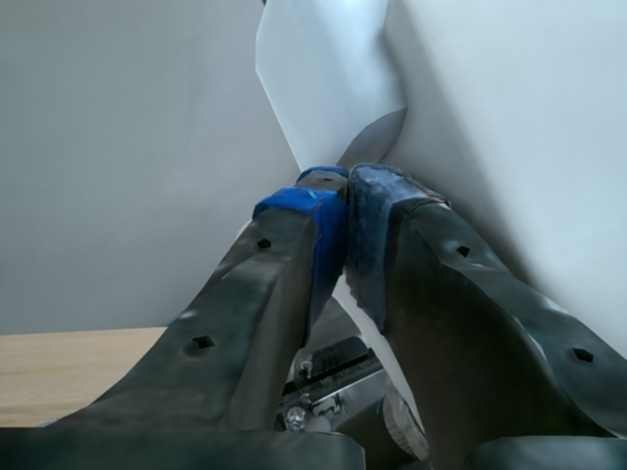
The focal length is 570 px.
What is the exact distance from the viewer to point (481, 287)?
0.07 meters

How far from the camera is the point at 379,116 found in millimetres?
106

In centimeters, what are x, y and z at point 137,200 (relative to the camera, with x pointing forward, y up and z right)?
(111.7, 6.8, -34.7)

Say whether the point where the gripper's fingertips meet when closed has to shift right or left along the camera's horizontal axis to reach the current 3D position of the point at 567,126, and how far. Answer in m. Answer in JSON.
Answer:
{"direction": "right", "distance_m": 0.040}

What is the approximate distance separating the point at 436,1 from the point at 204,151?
3.662 feet

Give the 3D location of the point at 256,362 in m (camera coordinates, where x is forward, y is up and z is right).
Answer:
(0.060, -0.014, -0.006)

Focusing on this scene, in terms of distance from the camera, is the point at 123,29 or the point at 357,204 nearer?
the point at 357,204

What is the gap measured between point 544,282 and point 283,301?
4.3 centimetres

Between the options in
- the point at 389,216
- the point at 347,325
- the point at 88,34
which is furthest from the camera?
the point at 88,34

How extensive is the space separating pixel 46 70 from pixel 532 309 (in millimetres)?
941

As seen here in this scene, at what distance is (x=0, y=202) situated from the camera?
0.91 meters

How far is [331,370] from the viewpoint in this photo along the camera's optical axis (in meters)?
0.25

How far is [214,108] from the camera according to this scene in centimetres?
114.3

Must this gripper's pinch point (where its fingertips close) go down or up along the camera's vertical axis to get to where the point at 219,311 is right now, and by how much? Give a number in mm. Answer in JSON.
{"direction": "down", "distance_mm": 21}

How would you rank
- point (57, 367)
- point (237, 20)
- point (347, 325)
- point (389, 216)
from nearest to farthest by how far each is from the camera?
point (389, 216) < point (347, 325) < point (57, 367) < point (237, 20)

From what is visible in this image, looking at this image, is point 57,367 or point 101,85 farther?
point 101,85

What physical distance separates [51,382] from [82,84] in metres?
0.60

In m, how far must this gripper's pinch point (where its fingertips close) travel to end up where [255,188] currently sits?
1.26

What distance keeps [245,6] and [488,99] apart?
1067 mm

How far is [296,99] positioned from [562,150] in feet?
0.18

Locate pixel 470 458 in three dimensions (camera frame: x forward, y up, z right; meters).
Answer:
(0.043, -0.017, 0.012)

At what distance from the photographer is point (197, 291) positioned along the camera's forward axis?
55.29 inches

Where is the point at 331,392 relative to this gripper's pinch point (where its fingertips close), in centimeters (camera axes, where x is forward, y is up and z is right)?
(11.8, -7.9, 0.1)

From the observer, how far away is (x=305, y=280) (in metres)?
0.09

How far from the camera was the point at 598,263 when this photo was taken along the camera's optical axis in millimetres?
96

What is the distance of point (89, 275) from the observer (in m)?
1.12

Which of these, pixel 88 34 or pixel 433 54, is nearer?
pixel 433 54
